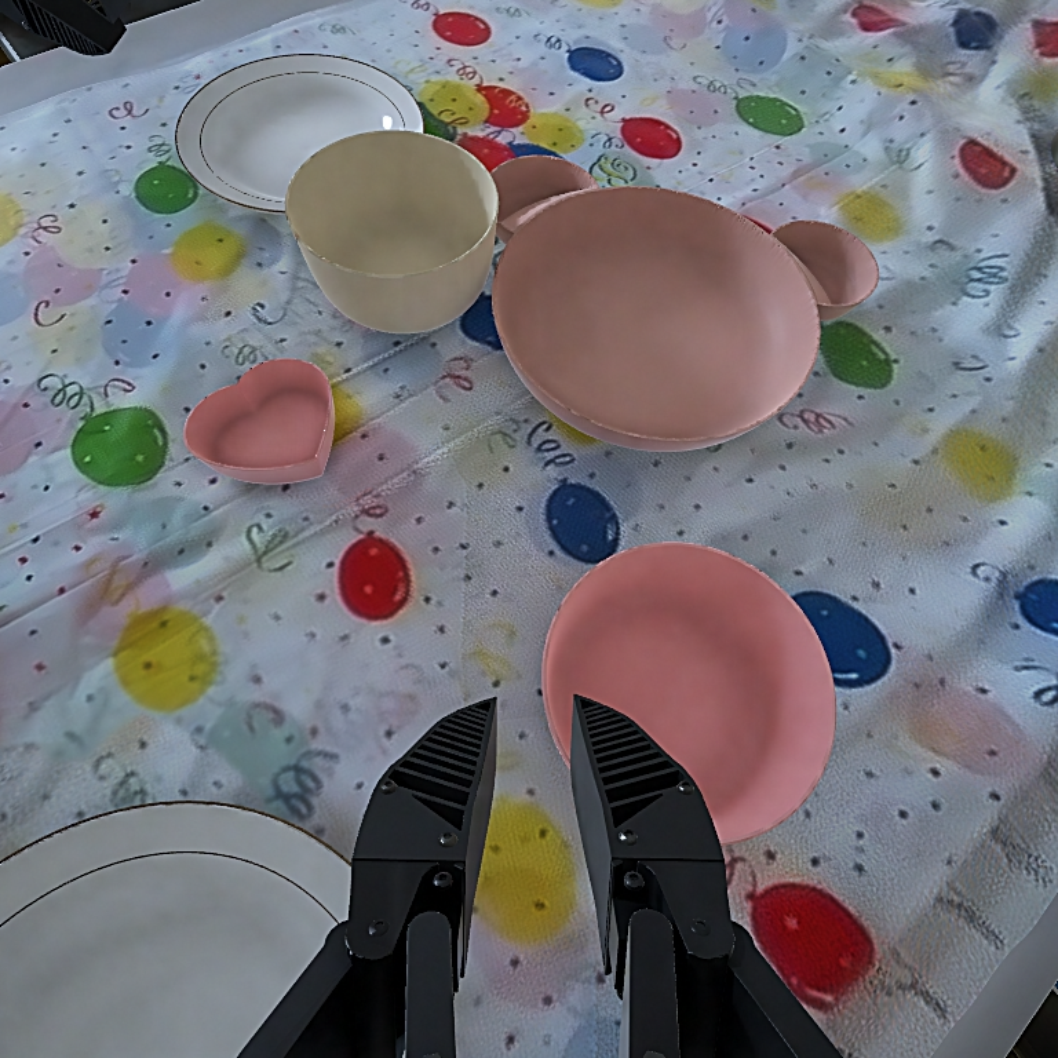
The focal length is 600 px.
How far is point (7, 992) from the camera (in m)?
0.205
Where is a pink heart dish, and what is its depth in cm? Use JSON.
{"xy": [288, 394], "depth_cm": 31.9}
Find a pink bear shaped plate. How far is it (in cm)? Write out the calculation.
Location: (718, 340)
Opposite edges: (493, 278), (816, 357)
Size in pixels = √((816 − 493)² + (357 − 278)²) = 333 px
Physical size ≈ 17.8 cm
Depth = focal length × physical size / size in pixels = 600 × 17.8 / 333 = 32.1 cm
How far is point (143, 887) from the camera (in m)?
0.215
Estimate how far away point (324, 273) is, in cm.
29.5
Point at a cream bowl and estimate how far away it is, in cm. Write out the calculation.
Location: (378, 236)
Opposite edges: (391, 129), (391, 333)
Size in pixels = 333 − 129 = 204 px
Physical size ≈ 11.3 cm
Depth = focal length × physical size / size in pixels = 600 × 11.3 / 204 = 33.2 cm
